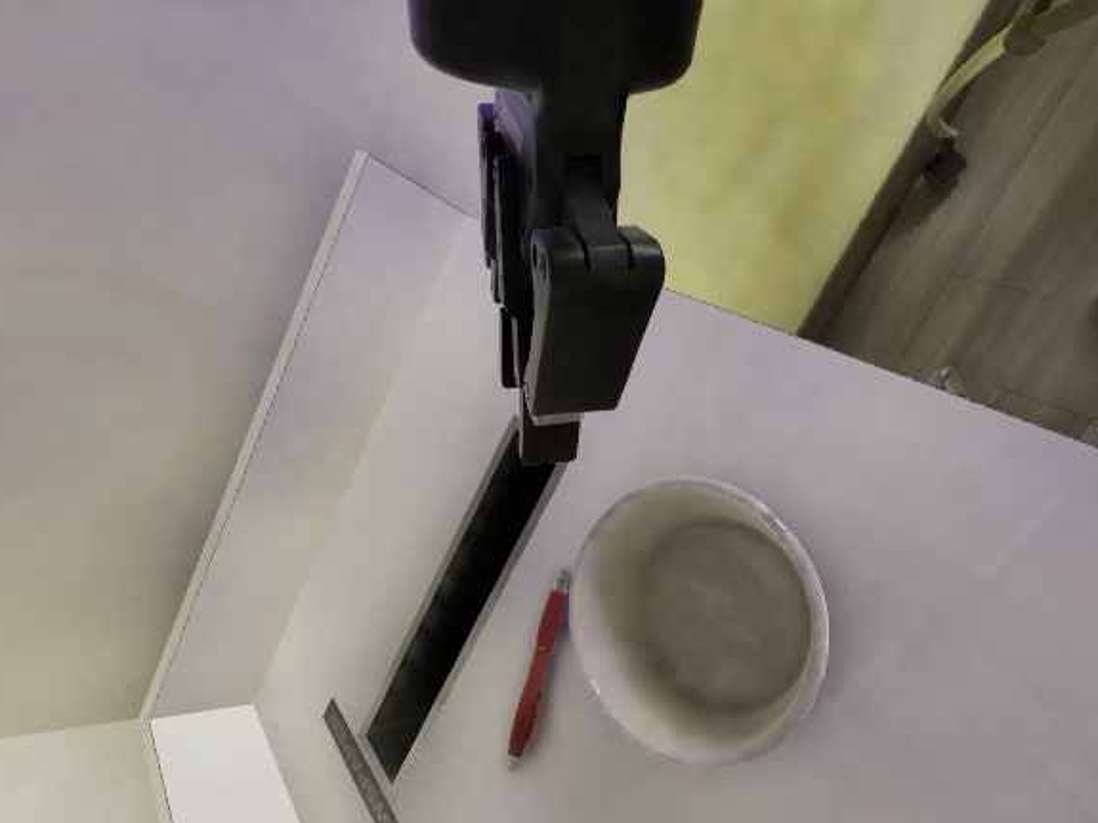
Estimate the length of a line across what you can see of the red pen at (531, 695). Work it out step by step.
Real size ≈ 14.0 cm
Edge pixels: (513, 770), (563, 569)
Size in the image = √((563 − 513)² + (770 − 569)²) = 207 px
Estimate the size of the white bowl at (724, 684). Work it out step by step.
Real size ≈ 12.8 cm
Edge pixels: (698, 477), (698, 769)
Size in the image = 769 − 477 = 292 px
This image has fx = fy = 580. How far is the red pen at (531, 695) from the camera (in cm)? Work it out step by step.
Distance from the camera = focal length × real size / size in the image = 580 × 14.0 / 207 = 39.2 cm
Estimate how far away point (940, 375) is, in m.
0.347
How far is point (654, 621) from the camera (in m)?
0.327
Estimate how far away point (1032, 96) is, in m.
0.990
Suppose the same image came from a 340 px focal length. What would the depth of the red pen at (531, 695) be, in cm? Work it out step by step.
Distance from the camera = focal length × real size / size in the image = 340 × 14.0 / 207 = 23.0 cm
